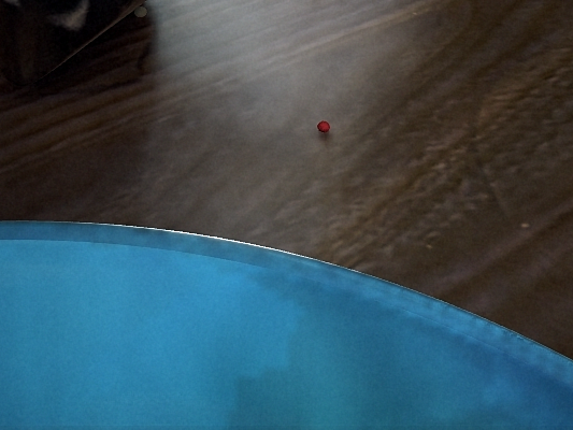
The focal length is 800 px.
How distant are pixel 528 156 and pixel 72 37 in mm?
122

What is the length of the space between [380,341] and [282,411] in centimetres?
1.4

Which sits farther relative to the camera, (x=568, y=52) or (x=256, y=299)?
(x=568, y=52)

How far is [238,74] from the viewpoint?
225mm

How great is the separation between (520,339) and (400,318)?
1.1 centimetres

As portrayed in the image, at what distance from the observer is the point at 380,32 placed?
24.5 cm

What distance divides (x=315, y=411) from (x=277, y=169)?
117 millimetres

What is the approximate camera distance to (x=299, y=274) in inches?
3.14

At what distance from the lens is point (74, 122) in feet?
0.674

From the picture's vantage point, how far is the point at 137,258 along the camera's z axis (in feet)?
0.270

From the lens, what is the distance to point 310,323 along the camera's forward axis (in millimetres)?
81

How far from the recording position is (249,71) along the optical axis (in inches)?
8.91

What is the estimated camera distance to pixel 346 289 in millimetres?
79

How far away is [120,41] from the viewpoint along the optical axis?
23.5 centimetres

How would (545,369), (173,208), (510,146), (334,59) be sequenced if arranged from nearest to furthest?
(545,369)
(173,208)
(510,146)
(334,59)

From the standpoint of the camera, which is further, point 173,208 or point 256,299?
point 173,208

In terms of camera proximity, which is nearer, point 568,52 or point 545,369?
point 545,369

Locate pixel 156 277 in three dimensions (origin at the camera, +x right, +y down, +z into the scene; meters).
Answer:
(-0.014, 0.007, 0.083)

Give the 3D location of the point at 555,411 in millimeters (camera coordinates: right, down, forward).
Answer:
(24, 18, 73)

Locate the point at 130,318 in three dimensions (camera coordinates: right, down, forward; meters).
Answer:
(-0.017, 0.011, 0.085)

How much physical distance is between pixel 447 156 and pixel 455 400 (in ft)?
0.432

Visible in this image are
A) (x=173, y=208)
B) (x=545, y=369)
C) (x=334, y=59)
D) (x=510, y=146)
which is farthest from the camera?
(x=334, y=59)
